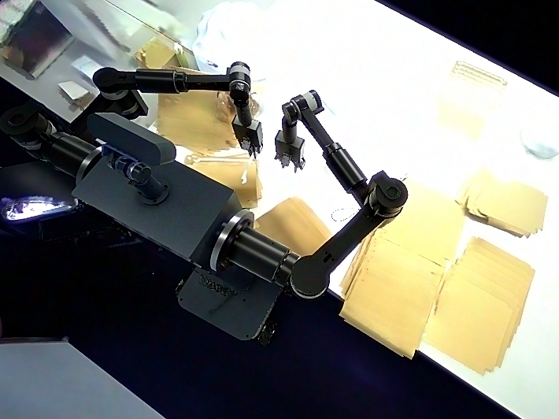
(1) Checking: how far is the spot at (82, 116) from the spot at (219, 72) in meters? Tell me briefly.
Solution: Estimated: 0.78 m.
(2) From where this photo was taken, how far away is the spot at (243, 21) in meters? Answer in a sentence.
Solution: Its depth is about 1.65 m.
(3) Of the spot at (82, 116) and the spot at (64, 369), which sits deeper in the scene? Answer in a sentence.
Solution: That's the spot at (64, 369).
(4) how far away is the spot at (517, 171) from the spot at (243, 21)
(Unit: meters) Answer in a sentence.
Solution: My estimate is 1.53 m.
